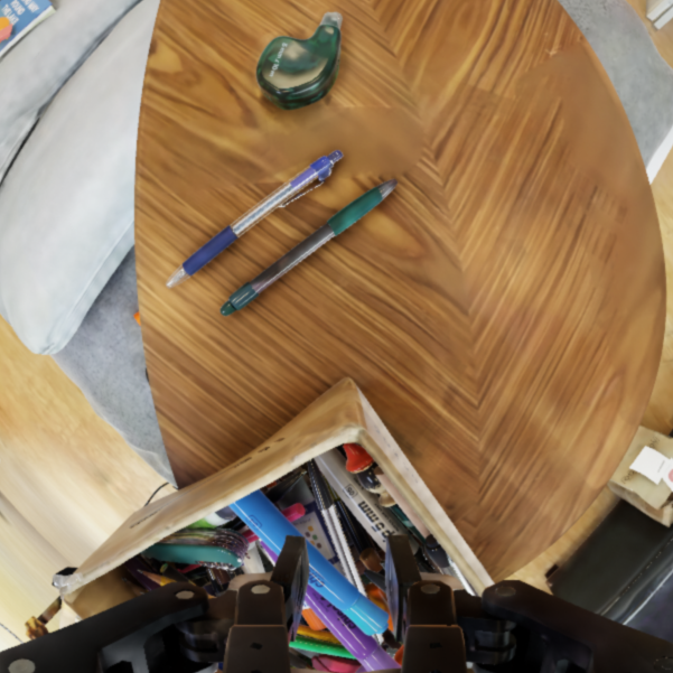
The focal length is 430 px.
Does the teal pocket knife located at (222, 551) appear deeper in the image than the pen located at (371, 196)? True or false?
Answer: false
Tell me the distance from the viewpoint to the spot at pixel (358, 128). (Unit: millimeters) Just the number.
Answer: 258
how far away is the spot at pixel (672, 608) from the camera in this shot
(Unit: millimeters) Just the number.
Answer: 842
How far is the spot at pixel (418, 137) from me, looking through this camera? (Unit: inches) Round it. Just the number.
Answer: 10
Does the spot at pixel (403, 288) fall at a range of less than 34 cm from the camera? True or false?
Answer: true
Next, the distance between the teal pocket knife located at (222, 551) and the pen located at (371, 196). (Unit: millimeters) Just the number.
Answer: 223
